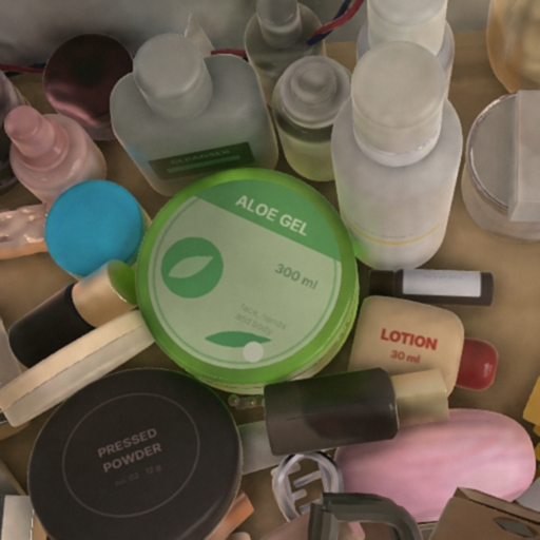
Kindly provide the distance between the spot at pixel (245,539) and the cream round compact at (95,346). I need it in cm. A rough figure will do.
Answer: 11 cm
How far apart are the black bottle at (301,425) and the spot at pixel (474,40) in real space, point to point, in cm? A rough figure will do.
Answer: 22 cm
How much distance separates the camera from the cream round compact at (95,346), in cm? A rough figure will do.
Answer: 39 cm
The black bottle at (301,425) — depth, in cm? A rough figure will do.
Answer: 40 cm
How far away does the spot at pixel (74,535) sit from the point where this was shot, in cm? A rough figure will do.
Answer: 39 cm
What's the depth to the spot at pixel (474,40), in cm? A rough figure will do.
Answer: 48 cm
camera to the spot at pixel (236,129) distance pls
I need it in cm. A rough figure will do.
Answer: 41 cm
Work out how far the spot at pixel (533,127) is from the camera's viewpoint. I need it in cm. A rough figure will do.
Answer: 39 cm
